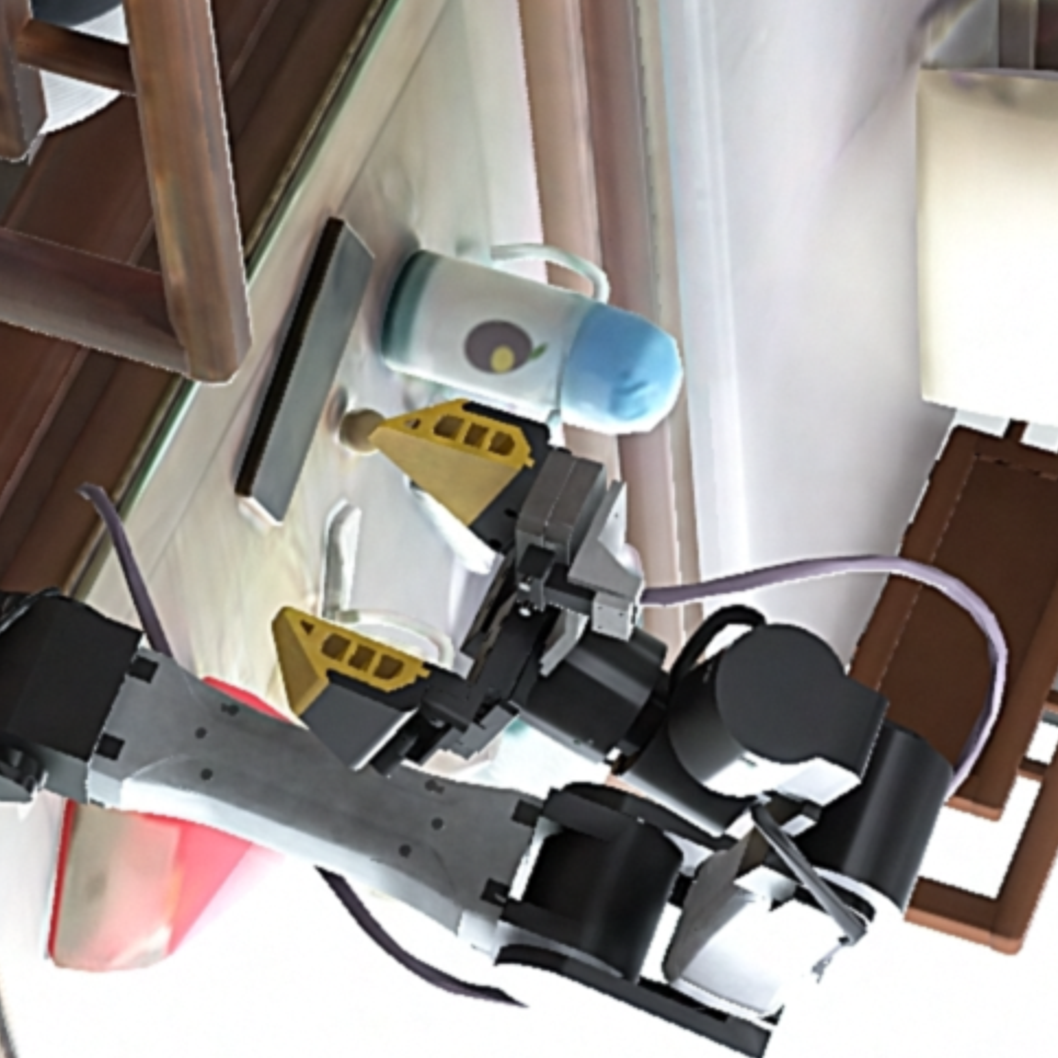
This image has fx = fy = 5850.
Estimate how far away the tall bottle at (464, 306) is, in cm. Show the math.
Actual size ≈ 10.8 cm
Opposite edges: (396, 281), (571, 347)
Apparent size = √((571 − 396)² + (347 − 281)²) = 187 px
Depth = focal length × actual size ÷ apparent size = 5850 × 10.8 ÷ 187 = 337.9 cm
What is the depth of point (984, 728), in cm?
238.8
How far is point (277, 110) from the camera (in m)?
3.10
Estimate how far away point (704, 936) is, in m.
2.51
